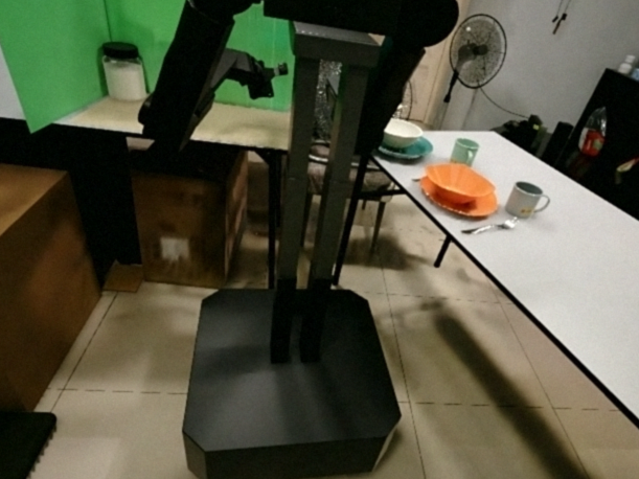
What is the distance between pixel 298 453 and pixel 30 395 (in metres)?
0.858

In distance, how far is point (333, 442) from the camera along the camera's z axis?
106.8 cm

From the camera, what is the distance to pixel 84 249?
155.4 centimetres

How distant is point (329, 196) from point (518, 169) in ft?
3.025

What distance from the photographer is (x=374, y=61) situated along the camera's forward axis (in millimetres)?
757

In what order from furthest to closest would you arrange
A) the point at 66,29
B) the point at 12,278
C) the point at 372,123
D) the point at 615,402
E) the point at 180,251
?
the point at 180,251
the point at 66,29
the point at 12,278
the point at 372,123
the point at 615,402

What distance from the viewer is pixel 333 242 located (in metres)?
1.002

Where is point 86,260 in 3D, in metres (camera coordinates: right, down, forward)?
(-0.864, 0.085, 1.576)

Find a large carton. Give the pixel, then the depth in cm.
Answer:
(0, 246), 111.3 cm

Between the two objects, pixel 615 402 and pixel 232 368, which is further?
pixel 232 368

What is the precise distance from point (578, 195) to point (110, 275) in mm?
1901

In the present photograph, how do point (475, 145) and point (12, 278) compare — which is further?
point (475, 145)

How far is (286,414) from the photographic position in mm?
1114

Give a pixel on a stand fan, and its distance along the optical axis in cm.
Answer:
(489, 44), 278.2 cm

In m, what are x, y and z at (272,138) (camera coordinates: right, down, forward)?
(-0.153, -0.336, 1.393)

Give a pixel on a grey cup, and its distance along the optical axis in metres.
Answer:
(523, 201), 1.133 metres

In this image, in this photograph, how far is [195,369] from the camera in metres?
1.203

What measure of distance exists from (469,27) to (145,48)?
6.815 ft

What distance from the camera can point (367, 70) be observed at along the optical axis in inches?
30.55

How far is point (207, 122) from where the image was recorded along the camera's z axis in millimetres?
1428
